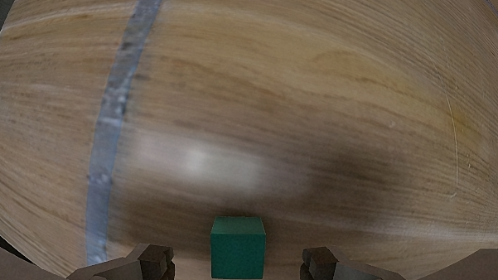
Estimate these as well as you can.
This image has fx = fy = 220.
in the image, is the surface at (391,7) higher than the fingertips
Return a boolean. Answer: true
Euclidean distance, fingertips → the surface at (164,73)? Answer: about 106 millimetres
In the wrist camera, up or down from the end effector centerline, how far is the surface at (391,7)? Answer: up: 160 millimetres
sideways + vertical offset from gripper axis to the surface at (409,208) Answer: right: 122 millimetres, up: 10 millimetres
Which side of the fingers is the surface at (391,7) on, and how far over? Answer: right: 118 millimetres
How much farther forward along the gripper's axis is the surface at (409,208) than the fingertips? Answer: about 29 millimetres
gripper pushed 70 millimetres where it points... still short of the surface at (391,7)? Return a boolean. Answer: false
